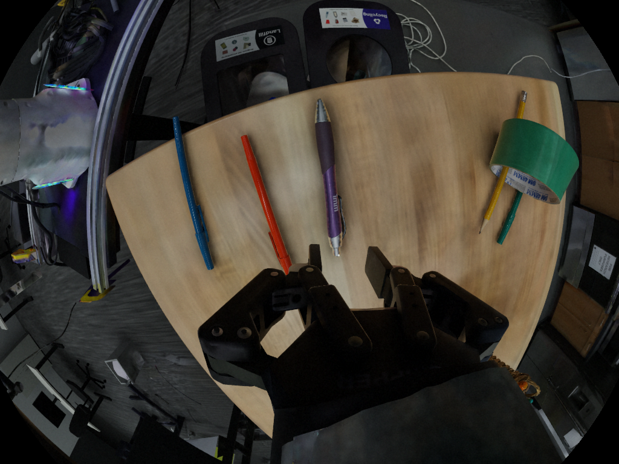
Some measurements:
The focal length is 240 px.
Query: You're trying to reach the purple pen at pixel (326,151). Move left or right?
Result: left
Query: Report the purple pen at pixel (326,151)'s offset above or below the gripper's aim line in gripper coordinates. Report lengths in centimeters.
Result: up 7.4cm
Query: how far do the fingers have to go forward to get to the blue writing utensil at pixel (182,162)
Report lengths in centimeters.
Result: 4.2cm
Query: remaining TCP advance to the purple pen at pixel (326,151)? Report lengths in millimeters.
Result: 33mm
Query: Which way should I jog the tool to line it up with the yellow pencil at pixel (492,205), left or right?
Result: right
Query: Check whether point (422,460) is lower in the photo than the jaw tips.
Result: yes
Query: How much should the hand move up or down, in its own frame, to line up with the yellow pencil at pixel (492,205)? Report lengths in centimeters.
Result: up 3.4cm
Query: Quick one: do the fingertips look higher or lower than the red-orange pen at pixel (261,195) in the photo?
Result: lower
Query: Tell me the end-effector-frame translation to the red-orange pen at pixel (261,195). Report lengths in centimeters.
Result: left 6.4cm, then up 3.7cm, then forward 4.0cm
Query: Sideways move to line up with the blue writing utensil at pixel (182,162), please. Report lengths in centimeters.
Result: left 13.7cm
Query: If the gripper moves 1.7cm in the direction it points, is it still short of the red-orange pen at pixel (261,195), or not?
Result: yes
